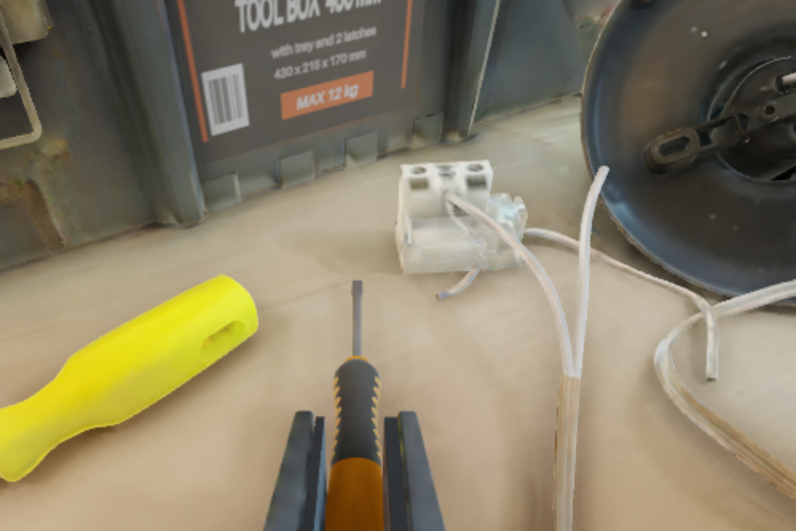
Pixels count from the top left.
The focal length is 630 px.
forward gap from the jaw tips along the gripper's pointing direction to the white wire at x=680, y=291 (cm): 9.5
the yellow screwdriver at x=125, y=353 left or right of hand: left
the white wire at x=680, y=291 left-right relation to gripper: right
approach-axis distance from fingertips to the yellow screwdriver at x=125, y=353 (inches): 1.6
